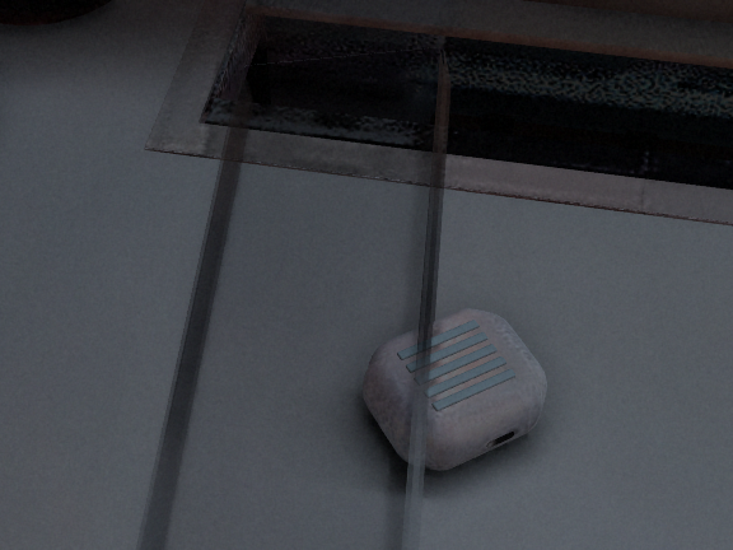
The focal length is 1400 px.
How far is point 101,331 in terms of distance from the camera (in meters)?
0.434

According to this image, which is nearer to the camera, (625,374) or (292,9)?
(625,374)

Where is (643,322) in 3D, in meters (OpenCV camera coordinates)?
(0.086, 0.015, 0.435)

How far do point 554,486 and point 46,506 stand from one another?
143 mm

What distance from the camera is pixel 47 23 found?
1.732 ft

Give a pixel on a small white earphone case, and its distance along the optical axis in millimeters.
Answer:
[471, 420], 386 millimeters

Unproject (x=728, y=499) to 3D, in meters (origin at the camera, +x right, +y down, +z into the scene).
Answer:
(0.101, 0.063, 0.394)

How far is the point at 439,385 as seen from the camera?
1.282 ft

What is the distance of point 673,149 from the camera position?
22.51 inches

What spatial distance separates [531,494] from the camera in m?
0.395

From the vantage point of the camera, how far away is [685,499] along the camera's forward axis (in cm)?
39.4

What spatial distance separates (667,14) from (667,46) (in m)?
0.020

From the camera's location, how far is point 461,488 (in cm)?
39.6

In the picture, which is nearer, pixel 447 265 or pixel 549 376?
pixel 549 376

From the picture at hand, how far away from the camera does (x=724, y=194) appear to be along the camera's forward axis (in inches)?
18.45

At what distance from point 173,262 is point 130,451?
0.073 metres

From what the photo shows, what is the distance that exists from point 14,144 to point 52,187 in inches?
1.06

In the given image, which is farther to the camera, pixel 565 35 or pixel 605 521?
pixel 565 35
